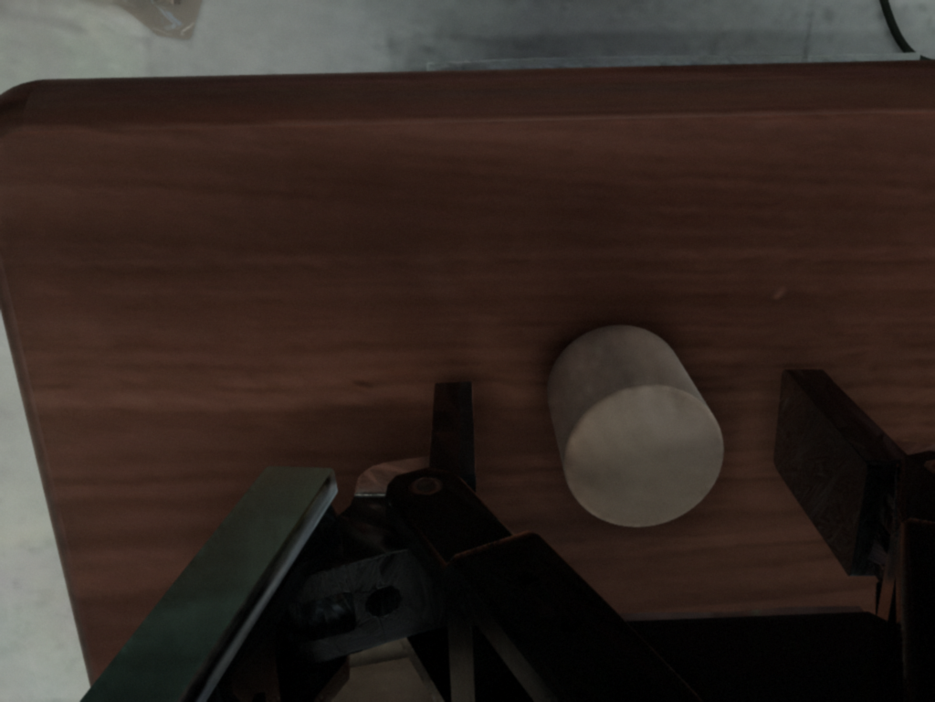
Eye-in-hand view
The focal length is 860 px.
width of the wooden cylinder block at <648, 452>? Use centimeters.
Roughly 2.8 centimeters.
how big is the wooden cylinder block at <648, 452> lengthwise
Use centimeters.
4.0 centimeters end to end.
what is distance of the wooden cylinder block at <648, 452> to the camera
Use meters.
Estimated at 0.151 meters.
